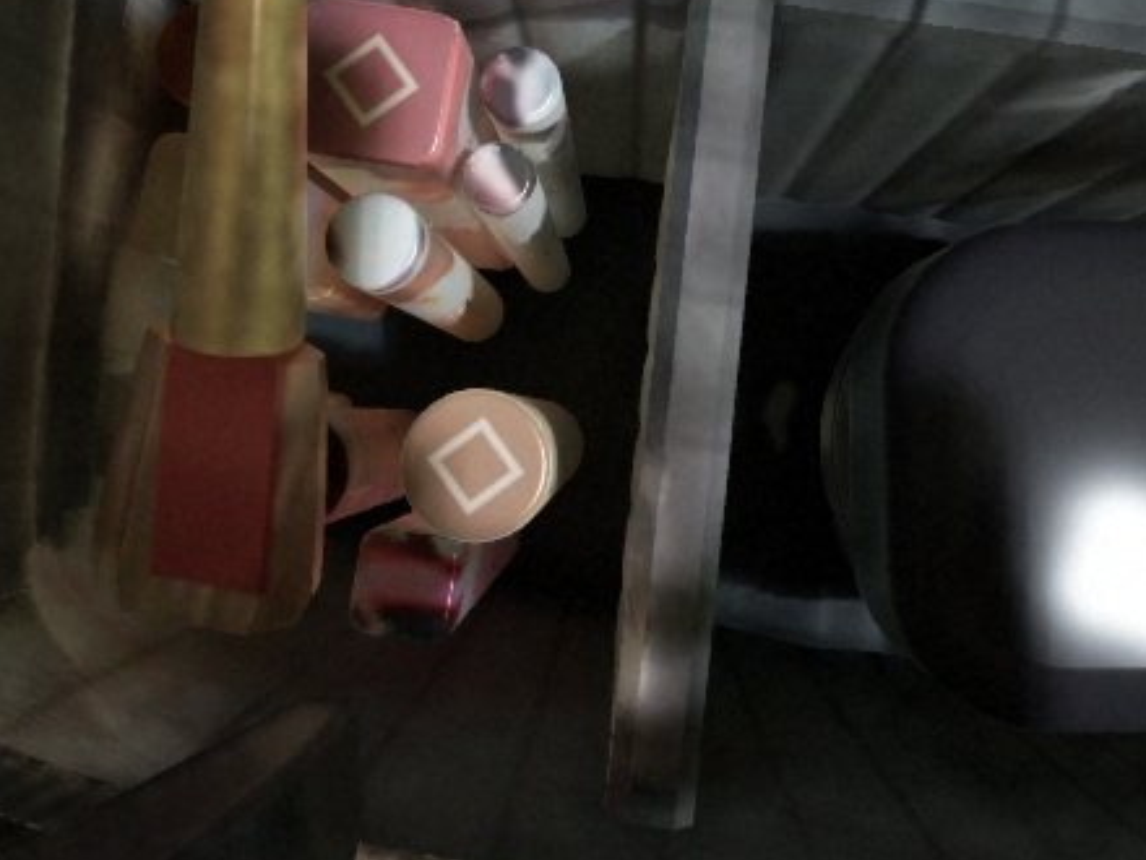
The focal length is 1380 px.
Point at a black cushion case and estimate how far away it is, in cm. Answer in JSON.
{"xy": [1087, 553], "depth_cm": 18.0}
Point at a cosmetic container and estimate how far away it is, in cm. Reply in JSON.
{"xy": [186, 543], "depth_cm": 15.4}
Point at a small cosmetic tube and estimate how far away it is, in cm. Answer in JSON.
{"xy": [363, 228], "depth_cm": 16.6}
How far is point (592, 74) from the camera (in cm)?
19.8
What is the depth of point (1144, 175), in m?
0.216
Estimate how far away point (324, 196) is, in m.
0.213
